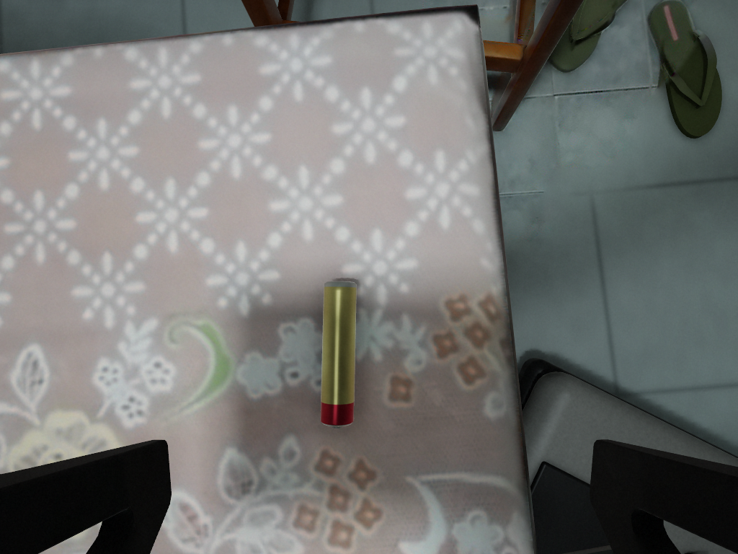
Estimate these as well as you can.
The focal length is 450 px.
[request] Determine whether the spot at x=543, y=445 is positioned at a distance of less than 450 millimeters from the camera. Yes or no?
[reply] No.
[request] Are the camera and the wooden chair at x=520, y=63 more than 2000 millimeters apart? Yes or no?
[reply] No.
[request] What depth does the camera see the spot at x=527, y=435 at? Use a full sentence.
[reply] The picture puts the spot at x=527, y=435 at a depth of 704 millimeters.
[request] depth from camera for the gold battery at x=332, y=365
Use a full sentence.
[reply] Relative to the camera, the gold battery at x=332, y=365 sits at a depth of 134 millimeters.
